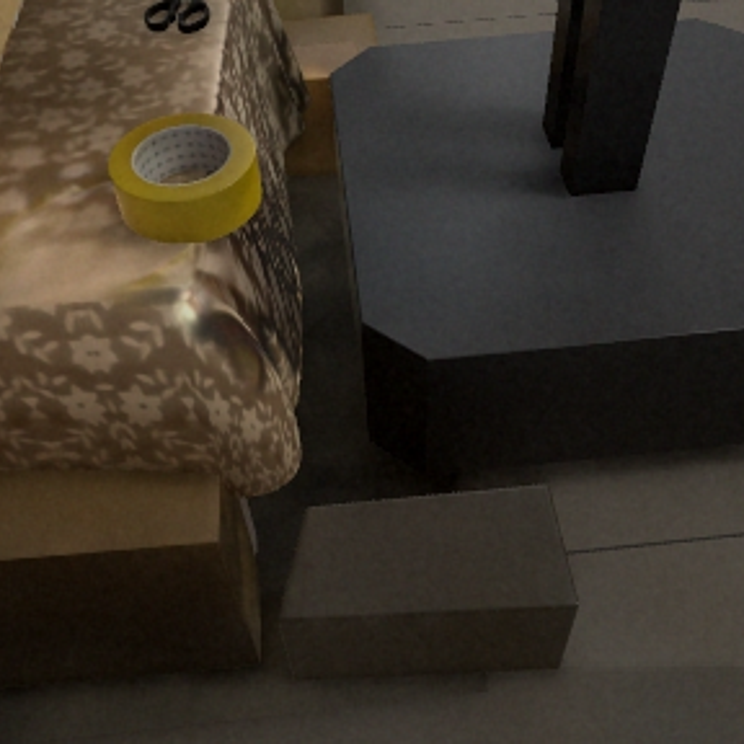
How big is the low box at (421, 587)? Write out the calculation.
Real span: about 27.2 cm
Endpoints: (281, 601), (570, 574)
Span in pixels = sqrt((570 - 281)^2 + (601 - 574)^2) = 290 px
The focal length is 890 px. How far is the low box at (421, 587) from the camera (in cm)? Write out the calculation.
Depth = focal length * real span / span in pixels = 890 * 27.2 / 290 = 83.5 cm
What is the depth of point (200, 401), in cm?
71.9
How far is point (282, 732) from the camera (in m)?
0.899
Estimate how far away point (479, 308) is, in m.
0.933
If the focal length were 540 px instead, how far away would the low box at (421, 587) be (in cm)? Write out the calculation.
Depth = focal length * real span / span in pixels = 540 * 27.2 / 290 = 50.6 cm
